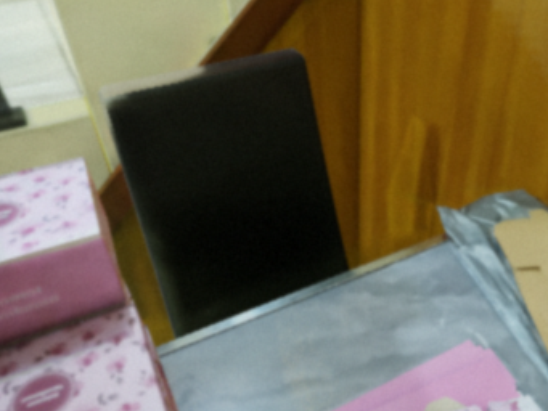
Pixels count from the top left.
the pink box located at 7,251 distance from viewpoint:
39.0 centimeters
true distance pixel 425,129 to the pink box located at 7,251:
88.2 centimeters
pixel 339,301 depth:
69.8 centimeters
